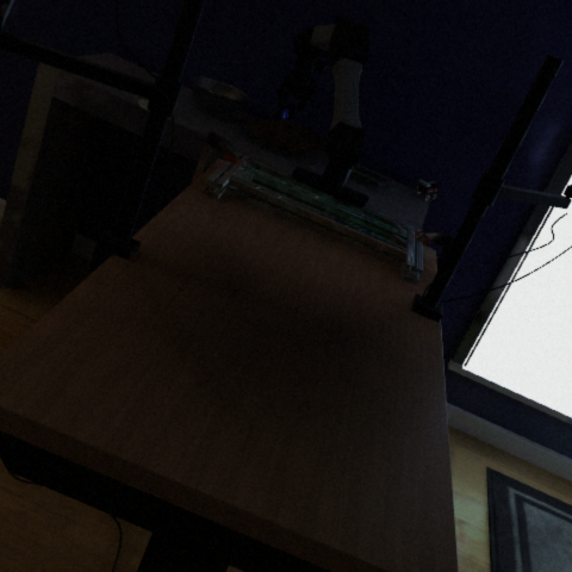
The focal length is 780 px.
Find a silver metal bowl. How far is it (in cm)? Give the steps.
Pixel: (221, 104)
Edges: (192, 87), (241, 107)
Span in pixels = √((241 − 192)² + (107 − 87)²) = 53 px
Real span ≈ 16.4 cm
Depth = focal length × real span ÷ span in pixels = 780 × 16.4 ÷ 53 = 241.4 cm
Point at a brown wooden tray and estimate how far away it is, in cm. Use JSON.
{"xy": [279, 129], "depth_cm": 246.3}
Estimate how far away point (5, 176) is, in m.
2.909
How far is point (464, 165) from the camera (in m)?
2.530
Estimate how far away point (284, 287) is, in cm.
142.8
